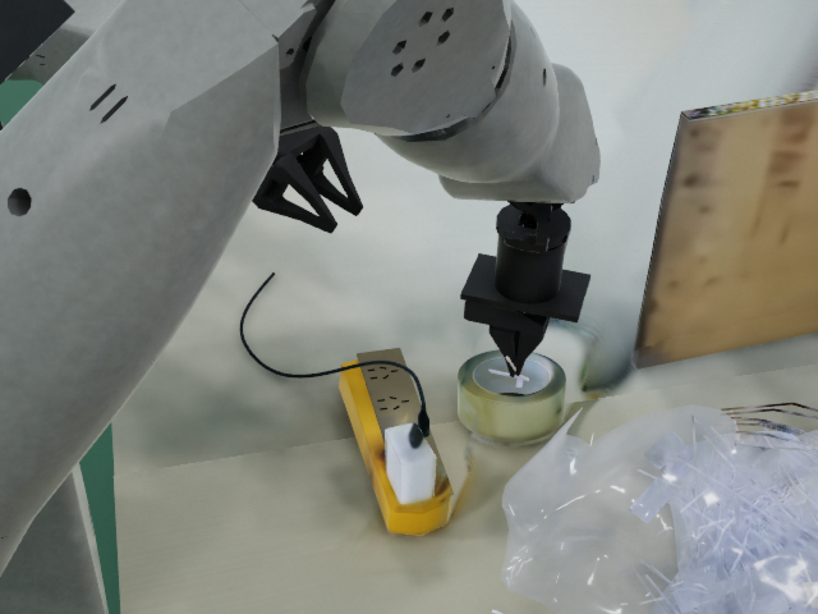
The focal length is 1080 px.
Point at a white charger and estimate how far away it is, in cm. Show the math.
Location: (412, 476)
Opposite edges: (408, 423), (413, 502)
Size in pixels = sqrt((413 - 408)^2 + (502 - 423)^2) = 79 px
True size: about 6.7 cm
Distance = focal length * true size / size in pixels = 1080 * 6.7 / 79 = 91.6 cm
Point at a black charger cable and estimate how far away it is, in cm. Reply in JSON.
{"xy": [423, 424], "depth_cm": 92.1}
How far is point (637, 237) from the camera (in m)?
1.338
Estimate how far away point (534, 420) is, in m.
1.011
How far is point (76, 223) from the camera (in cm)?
40.8
